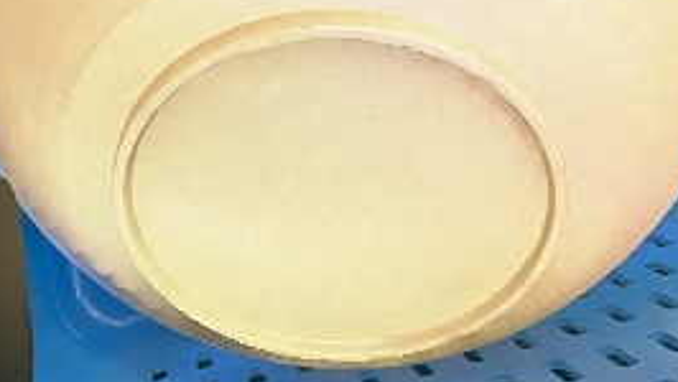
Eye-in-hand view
How much distance separates the camera from the point at [403, 225], in cm? Tell me briefly.
13.0 cm or so.
Could you tell me how far apart the point at [403, 225] and the point at [133, 146] really are, in cm? Tell me briefly.
Estimated: 3.2 cm.
What's the camera's distance to the point at [452, 230], in cm? Tell me briefly.
About 13.0 cm.
Give me the depth of the point at [133, 146]. Use cm. Tell me briefly.
The depth is 12.1 cm.
Is the point at [121, 159] more distant from the camera than 30 cm?
No
What distance separates the point at [110, 126] from the camera, in cm? Tell me briefly.
I'd say 12.3 cm.
